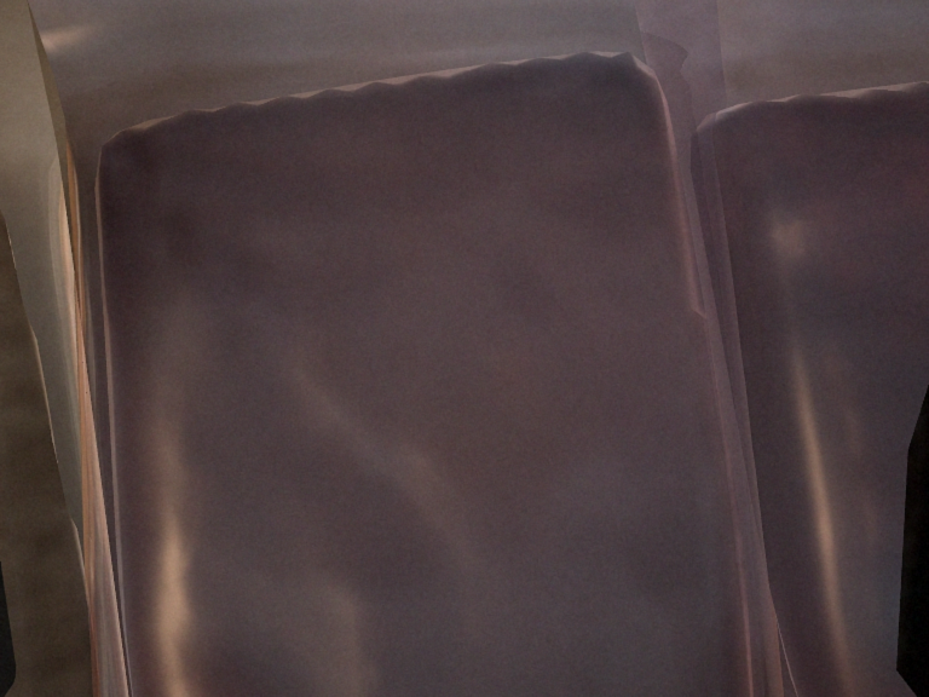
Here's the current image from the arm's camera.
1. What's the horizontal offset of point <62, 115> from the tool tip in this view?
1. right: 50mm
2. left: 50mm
2
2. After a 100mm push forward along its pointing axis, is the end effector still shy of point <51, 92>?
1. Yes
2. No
2
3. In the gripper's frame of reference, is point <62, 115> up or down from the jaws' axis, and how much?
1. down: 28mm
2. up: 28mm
2
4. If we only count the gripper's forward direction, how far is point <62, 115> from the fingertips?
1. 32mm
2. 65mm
2
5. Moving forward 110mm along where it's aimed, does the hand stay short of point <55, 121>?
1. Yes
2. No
2
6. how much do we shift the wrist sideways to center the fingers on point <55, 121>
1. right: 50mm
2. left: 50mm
2
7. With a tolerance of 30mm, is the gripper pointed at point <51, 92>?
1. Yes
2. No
2
